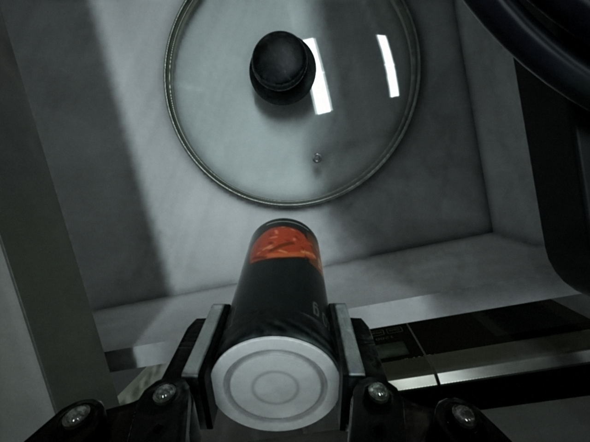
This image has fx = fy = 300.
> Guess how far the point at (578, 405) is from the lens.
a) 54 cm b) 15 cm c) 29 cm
b
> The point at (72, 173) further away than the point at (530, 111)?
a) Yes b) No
a
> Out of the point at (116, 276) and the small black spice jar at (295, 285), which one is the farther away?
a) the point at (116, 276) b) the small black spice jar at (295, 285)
a
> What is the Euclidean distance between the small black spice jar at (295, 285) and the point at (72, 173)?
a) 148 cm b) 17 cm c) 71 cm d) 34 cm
d
